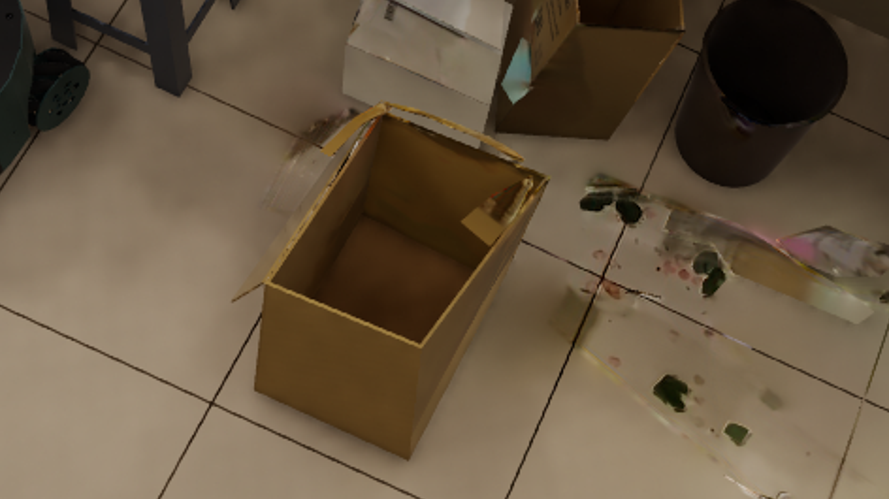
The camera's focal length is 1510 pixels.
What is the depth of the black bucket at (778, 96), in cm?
285.9
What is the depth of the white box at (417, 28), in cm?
265.8
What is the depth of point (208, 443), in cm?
249.5
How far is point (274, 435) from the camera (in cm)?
251.7
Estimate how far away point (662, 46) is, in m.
2.510
